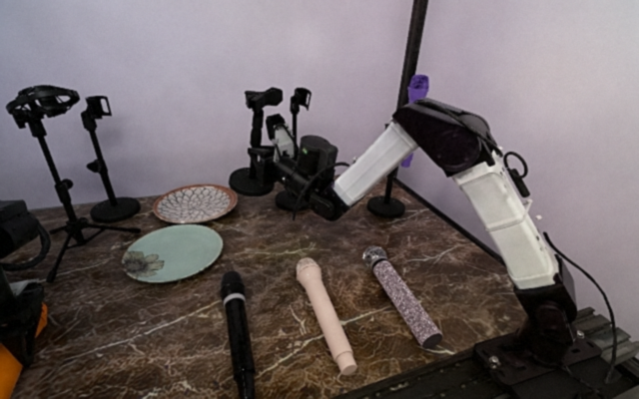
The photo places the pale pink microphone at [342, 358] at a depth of 18.3 in.
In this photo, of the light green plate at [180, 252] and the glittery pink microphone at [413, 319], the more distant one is the light green plate.
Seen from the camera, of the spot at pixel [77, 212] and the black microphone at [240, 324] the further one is the spot at pixel [77, 212].
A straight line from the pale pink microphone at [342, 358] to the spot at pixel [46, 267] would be 24.7 in long.
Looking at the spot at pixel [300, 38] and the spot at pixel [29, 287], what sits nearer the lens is the spot at pixel [29, 287].
